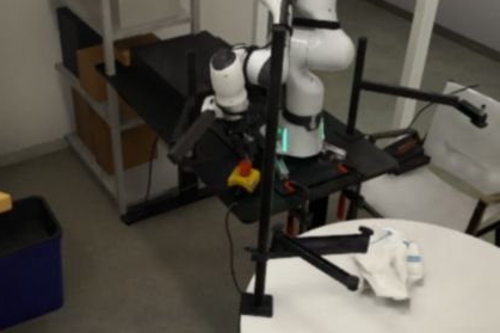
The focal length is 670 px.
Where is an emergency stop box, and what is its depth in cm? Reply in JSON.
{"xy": [242, 183], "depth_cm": 198.9}
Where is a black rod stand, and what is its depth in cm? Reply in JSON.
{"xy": [273, 97], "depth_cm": 139.6}
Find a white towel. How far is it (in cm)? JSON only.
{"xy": [388, 247], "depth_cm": 187.0}
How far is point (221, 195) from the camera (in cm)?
202.9
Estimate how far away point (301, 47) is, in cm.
191.8
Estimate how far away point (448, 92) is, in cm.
266.6
